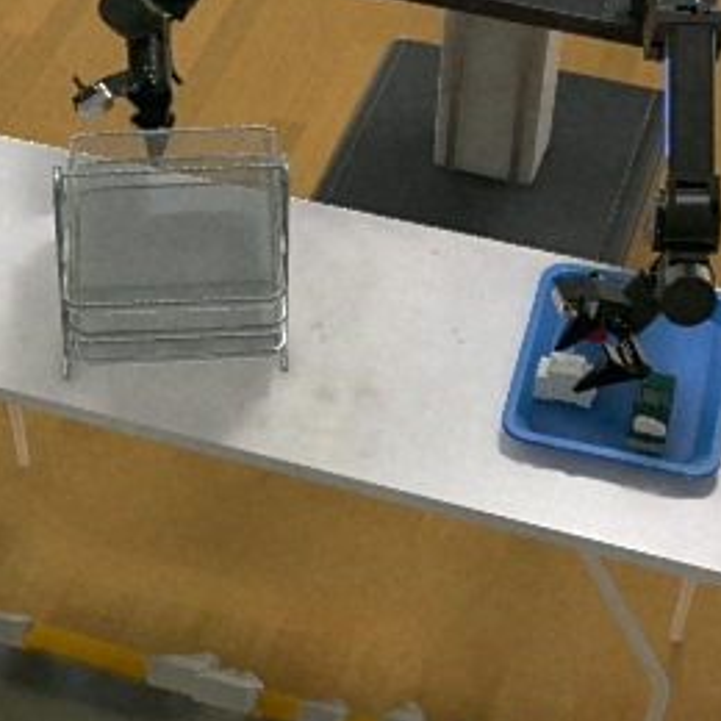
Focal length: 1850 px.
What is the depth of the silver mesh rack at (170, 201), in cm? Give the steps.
Actual size ≈ 26.9 cm
Opposite edges: (58, 256), (288, 247)
Apparent size = sqrt((288 - 58)^2 + (256 - 247)^2) = 230 px
Depth = focal length * actual size / apparent size = 1850 * 26.9 / 230 = 216.4 cm
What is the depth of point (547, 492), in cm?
213.3
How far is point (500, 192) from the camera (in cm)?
308.8
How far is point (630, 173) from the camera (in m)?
3.130
